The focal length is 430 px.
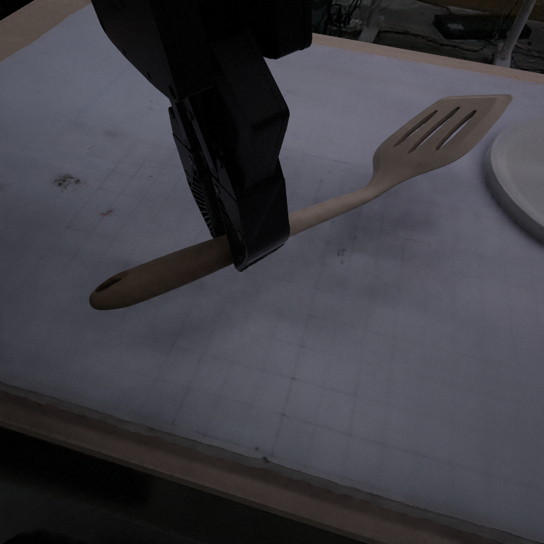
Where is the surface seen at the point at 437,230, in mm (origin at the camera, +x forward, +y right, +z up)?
(353, 136, 34)

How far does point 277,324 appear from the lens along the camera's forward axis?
0.949 feet

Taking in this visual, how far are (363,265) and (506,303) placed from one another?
105 millimetres

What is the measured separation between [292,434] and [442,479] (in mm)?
84

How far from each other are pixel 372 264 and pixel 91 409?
0.704ft

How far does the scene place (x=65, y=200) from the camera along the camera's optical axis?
35.1 centimetres

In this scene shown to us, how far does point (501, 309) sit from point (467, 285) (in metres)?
0.028

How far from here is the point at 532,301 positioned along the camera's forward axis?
12.35 inches

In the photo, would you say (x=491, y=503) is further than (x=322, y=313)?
No

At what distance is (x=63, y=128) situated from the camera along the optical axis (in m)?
0.410

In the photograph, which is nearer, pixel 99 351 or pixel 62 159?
pixel 99 351

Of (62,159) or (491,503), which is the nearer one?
(491,503)

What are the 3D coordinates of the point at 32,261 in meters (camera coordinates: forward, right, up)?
(0.311, -0.173, 0.008)

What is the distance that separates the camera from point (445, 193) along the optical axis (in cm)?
38.3

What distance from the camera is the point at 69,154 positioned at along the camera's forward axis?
0.386 metres

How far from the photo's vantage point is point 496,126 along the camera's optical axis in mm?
455

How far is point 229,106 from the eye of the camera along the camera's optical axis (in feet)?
0.500

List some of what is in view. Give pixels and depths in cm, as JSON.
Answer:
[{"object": "slotted spatula", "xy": [392, 159], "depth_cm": 31.1}]
